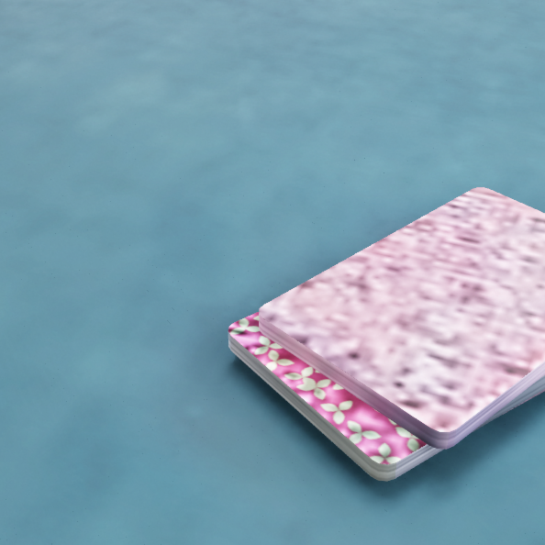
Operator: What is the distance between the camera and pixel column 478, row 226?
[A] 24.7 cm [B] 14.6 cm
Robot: [A]
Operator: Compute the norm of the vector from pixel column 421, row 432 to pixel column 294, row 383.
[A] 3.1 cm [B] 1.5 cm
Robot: [A]
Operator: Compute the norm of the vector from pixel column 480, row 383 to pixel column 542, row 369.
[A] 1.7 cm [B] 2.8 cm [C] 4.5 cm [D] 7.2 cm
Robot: [A]
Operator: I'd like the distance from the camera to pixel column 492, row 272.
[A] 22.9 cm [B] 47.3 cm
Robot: [A]
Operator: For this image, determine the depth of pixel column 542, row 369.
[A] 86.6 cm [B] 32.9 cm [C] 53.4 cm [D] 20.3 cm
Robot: [D]
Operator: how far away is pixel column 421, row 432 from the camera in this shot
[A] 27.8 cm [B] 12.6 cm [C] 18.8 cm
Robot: [C]
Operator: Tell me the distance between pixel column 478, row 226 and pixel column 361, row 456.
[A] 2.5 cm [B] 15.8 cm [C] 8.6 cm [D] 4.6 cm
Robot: [C]
